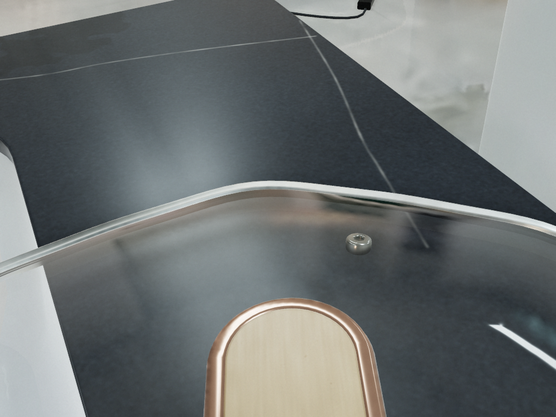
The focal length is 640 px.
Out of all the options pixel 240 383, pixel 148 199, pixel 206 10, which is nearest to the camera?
pixel 240 383

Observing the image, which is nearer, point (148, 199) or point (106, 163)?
point (148, 199)

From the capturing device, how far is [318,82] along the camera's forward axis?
362mm

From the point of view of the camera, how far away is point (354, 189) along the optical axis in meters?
0.261

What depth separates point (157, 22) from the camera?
1.434 ft

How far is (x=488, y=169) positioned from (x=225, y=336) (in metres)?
0.198

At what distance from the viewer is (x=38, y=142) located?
32.5 cm

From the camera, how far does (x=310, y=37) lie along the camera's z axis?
40.9 centimetres

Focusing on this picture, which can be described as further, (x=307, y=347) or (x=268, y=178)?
(x=268, y=178)

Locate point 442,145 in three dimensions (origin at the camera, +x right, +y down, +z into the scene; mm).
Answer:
(80, -31, 308)

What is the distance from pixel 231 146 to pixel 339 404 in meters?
0.211

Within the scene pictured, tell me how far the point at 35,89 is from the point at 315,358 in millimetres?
300

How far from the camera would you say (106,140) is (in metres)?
0.324

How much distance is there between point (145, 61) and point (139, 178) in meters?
0.123

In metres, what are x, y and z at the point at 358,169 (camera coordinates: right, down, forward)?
(0.037, -0.018, 0.296)

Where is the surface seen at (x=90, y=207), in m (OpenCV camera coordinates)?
(-0.083, -0.001, 0.282)

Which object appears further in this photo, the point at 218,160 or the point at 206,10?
the point at 206,10

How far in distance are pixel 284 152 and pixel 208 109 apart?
0.059 metres

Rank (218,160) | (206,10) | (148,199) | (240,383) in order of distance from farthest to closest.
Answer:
1. (206,10)
2. (218,160)
3. (148,199)
4. (240,383)

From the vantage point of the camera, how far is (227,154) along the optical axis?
1.016ft

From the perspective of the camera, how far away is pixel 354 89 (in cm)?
35.4

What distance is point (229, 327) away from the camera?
0.133 meters

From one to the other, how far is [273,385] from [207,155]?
20.0cm
